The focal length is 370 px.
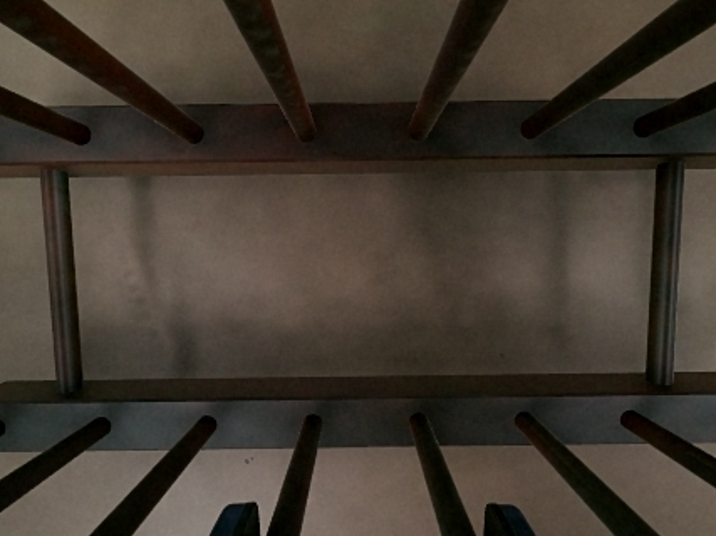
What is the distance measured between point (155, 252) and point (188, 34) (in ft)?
0.329

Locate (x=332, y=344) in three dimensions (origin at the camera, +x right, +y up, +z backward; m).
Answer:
(-0.012, -0.037, -0.177)

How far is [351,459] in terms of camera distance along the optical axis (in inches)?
7.09

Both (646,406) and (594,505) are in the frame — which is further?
(646,406)

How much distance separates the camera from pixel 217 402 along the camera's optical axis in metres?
0.133

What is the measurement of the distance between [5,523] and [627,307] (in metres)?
0.326

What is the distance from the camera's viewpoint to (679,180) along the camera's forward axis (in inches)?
5.38

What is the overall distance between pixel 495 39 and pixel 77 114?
17.3 cm

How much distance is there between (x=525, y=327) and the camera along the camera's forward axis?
0.178 m

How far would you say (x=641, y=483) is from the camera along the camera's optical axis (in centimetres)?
18.2

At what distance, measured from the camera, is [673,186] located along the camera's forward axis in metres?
0.137

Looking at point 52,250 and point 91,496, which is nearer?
point 52,250

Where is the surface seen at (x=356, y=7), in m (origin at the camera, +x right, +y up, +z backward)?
(-0.001, 0.117, -0.170)

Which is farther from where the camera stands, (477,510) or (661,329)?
(477,510)

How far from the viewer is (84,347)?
17.6 centimetres

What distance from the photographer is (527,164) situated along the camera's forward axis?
140 mm

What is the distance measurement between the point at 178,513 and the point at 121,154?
0.171 meters
